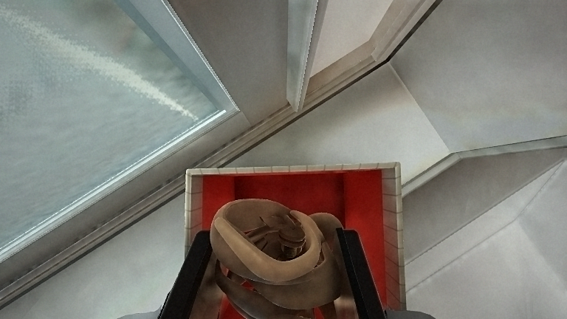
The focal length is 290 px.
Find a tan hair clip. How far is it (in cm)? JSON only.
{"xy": [269, 252], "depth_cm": 9.9}
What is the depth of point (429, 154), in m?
0.183
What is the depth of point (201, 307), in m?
0.068
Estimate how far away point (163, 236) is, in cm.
18.1
